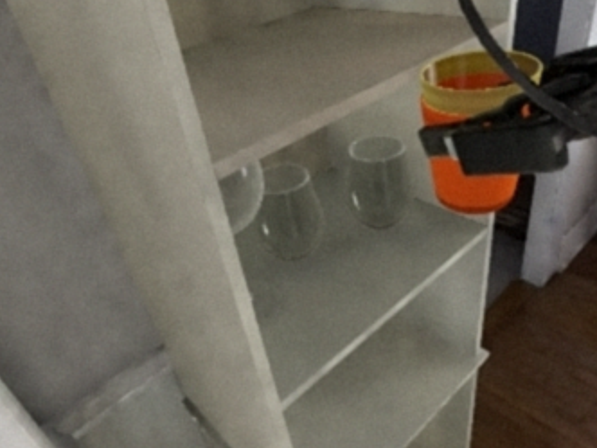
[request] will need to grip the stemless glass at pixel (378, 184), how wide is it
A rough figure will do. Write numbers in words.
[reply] Eight centimetres
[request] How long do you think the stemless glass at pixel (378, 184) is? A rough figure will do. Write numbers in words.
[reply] Twelve centimetres
